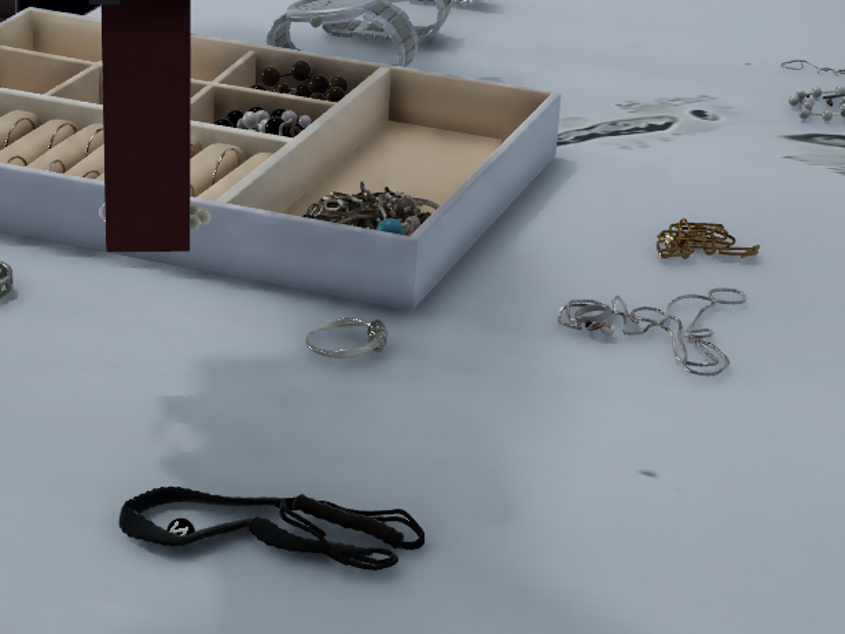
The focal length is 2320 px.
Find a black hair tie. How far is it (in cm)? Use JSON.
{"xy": [276, 538], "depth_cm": 58.5}
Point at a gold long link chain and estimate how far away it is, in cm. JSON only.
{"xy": [716, 228], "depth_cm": 76.1}
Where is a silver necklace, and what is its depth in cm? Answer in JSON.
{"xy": [596, 305], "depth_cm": 71.1}
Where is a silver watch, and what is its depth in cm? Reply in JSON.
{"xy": [393, 19], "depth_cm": 88.4}
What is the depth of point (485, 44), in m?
0.941
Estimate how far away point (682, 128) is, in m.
0.861
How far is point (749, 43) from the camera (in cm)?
95.1
